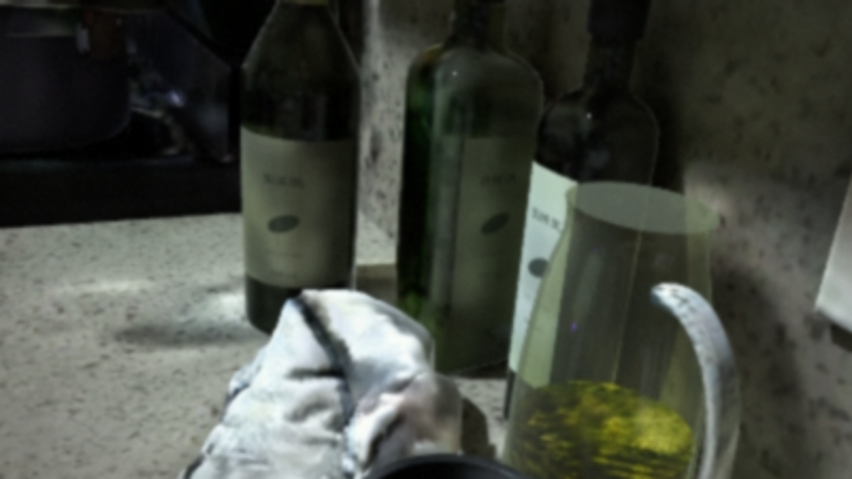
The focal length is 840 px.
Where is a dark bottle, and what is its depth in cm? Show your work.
Location: (301, 103)
Edges: (240, 168), (359, 168)
Span in pixels = 359 − 240 = 119 px
Real span ≈ 7.8 cm
Distance from the camera = focal length × real span ÷ span in pixels = 840 × 7.8 ÷ 119 = 55.1 cm
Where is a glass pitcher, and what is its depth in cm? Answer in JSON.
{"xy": [654, 335], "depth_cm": 38.3}
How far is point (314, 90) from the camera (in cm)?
53.6
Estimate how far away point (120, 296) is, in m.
0.639
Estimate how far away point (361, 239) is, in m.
0.806
